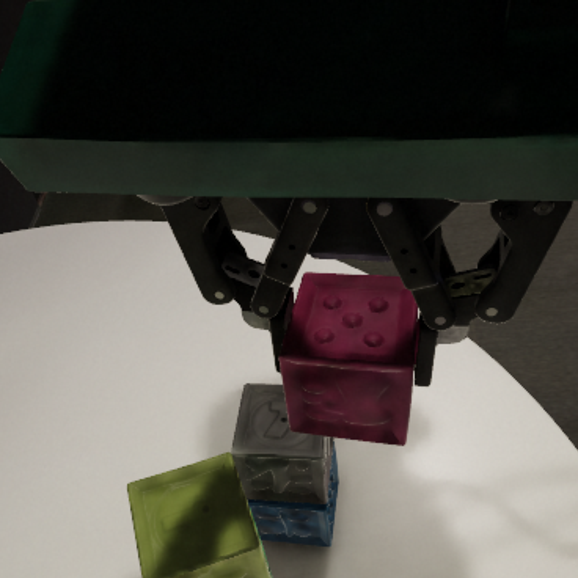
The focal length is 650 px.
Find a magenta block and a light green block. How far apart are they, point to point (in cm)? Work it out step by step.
Magenta block: at (344, 340), depth ≈ 27.1 cm
Light green block: at (173, 530), depth ≈ 29.5 cm
Offset across the image ≈ 11.3 cm
Depth offset = 29.5 - 27.1 = 2.4 cm
Distance = sqrt(offset across the image^2 + depth offset^2) = sqrt(11.3^2 + 2.4^2) = 11.6 cm
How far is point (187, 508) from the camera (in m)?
0.301
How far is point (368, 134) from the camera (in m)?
0.106
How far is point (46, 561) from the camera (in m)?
0.474
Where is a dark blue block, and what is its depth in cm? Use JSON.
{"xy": [277, 515], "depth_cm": 42.9}
